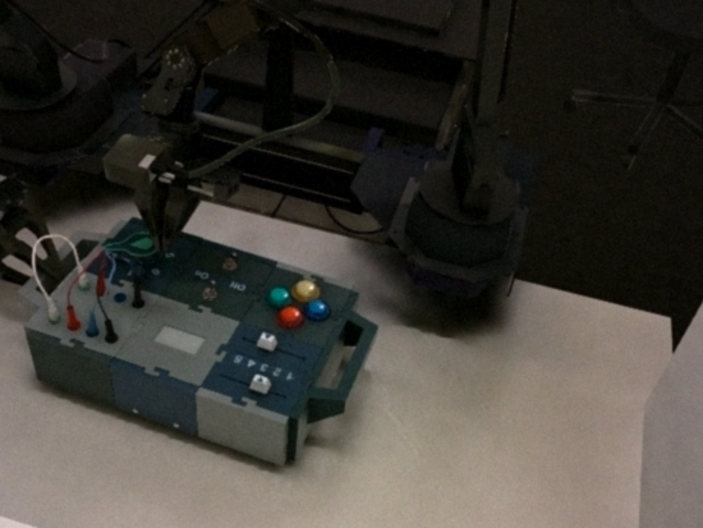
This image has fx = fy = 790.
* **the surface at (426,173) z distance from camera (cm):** 98.1
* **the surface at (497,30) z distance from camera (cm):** 79.6
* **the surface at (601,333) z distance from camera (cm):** 105.8
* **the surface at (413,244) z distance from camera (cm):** 98.4
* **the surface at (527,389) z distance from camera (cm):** 97.4
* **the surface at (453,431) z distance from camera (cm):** 91.7
